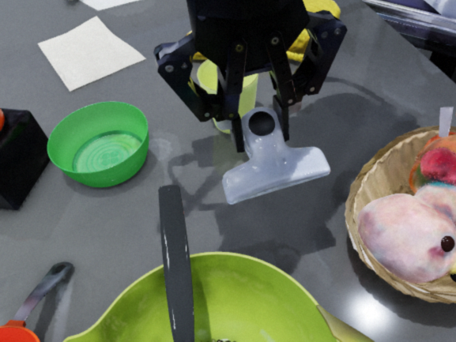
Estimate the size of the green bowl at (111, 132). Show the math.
True size ~ 12.2 cm
Edges: (47, 144), (148, 144)
Size in pixels = 148 - 47 = 101 px
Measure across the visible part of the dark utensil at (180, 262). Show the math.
True size ~ 2.1 cm
Edges: (163, 264), (190, 262)
Size in pixels = sqrt((190 - 163)**2 + (264 - 262)**2) = 27 px
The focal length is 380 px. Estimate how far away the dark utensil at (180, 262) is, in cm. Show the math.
Depth = focal length * true size / size in pixels = 380 * 2.1 / 27 = 29.6 cm
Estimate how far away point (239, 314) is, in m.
0.349
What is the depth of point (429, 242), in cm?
32.4
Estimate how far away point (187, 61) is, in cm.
25.4
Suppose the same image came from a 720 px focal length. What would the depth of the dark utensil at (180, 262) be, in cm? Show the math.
Depth = focal length * true size / size in pixels = 720 * 2.1 / 27 = 56.0 cm
